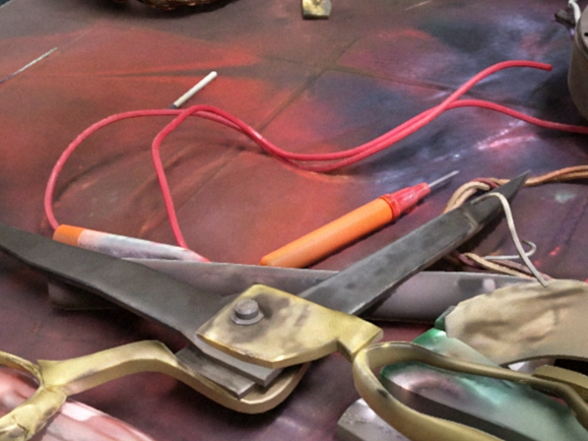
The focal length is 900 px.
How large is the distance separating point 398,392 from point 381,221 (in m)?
0.09

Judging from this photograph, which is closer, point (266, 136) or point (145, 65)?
point (266, 136)

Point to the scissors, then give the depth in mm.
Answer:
[267, 327], 259 mm

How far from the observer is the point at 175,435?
265mm

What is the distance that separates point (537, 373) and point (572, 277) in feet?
0.26

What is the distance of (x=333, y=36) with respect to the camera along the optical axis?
47.5 cm

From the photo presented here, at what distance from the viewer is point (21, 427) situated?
0.23 meters

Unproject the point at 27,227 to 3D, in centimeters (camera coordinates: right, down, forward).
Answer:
(-10.6, 0.2, 35.4)

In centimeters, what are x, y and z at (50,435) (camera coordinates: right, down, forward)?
(-6.8, 6.0, 24.7)

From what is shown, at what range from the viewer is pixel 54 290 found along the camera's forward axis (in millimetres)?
301

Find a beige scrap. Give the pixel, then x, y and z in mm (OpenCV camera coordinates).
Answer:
[583, 335], at (82, 33, 263)

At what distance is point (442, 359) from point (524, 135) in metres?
0.17

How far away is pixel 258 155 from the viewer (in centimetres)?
38.6

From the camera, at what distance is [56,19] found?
51.7cm

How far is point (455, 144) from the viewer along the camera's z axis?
384 mm

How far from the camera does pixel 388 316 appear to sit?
0.957ft

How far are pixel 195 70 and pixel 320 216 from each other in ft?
0.47

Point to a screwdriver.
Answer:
(81,429)

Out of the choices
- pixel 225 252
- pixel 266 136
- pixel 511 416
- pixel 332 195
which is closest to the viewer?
pixel 511 416
